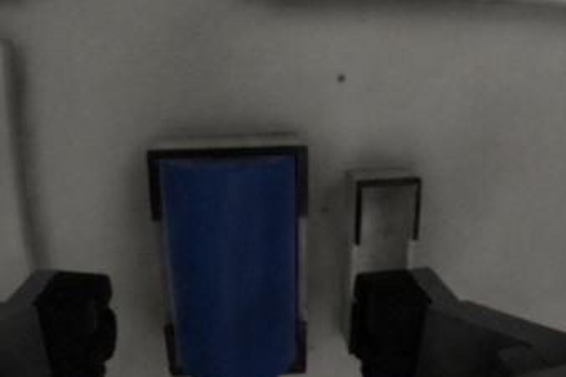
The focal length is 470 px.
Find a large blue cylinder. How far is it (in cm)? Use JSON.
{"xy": [236, 222], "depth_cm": 10.0}
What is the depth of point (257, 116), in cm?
13.0
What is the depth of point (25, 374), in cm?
6.5
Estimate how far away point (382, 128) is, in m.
0.13
